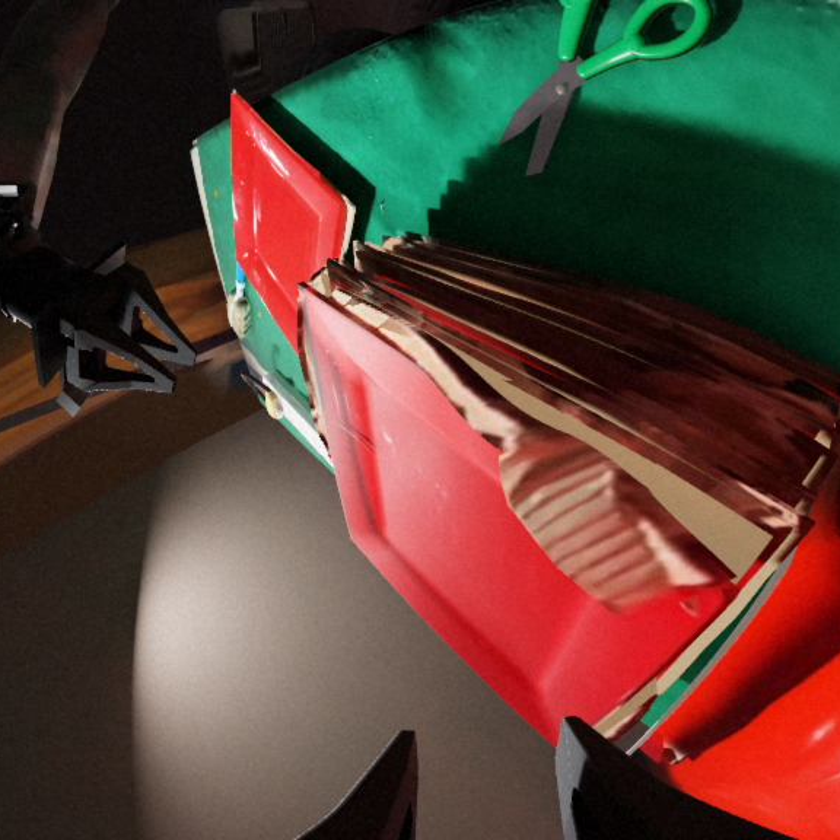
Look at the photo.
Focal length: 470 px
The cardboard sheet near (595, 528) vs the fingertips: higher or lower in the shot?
higher
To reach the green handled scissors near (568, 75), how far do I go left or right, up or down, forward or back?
40 mm to the right; 199 mm up; 102 mm forward
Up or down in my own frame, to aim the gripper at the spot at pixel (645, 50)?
up
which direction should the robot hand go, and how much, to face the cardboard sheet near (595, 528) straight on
31 mm to the right; 31 mm up
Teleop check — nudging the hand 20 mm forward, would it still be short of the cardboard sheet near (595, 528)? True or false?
true
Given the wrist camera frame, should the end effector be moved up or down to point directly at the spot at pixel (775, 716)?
down
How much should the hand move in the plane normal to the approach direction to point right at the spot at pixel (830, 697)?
156 mm to the right; 62 mm down
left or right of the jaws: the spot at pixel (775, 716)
right
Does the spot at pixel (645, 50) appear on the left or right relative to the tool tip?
right
